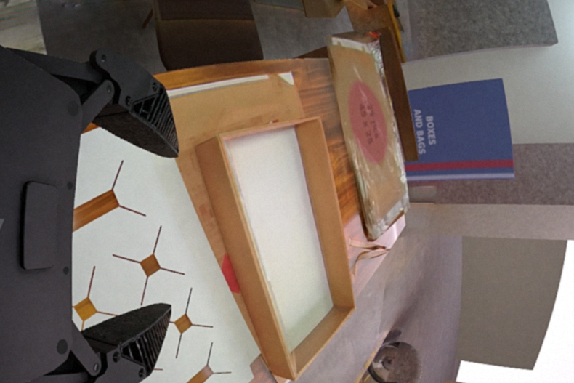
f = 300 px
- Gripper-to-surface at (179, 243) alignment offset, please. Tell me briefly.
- That's 0.113 m to the left and 0.016 m down.
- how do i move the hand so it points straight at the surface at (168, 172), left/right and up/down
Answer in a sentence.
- The move is 0.120 m to the left and 0.088 m up.
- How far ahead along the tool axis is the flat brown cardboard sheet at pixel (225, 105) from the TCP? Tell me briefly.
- 0.269 m more.
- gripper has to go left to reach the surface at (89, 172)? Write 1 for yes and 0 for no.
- 1
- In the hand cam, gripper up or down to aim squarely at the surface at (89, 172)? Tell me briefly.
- Camera frame says up.
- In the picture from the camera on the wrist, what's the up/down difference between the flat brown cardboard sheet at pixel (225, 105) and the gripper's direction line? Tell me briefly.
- Move 0.221 m up.
